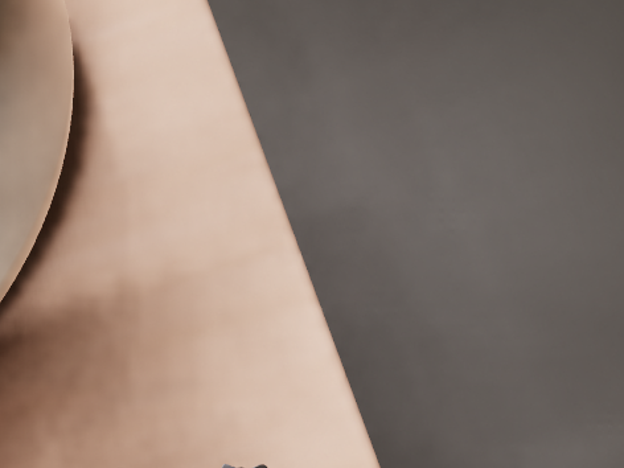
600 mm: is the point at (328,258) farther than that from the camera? No.
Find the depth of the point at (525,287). 264 mm.
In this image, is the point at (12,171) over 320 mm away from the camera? No.
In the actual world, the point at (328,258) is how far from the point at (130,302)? 123 mm.
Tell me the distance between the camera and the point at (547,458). 248 mm.
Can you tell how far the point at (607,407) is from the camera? 251 mm.
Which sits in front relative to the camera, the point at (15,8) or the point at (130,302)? The point at (15,8).
